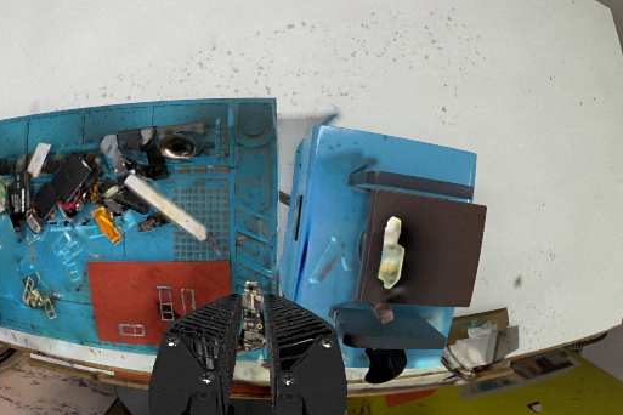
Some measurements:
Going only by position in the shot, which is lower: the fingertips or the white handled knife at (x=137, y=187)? the fingertips
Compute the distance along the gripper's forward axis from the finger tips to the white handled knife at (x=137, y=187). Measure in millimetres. 196 millimetres
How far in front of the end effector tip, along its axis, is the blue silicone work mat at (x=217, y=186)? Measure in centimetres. 20.4 centimetres
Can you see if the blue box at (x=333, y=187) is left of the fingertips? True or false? false
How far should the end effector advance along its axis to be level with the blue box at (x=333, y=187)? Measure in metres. 0.113 metres
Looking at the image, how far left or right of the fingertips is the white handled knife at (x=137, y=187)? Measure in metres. left: 0.133 metres
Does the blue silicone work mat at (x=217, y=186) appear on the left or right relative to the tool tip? left
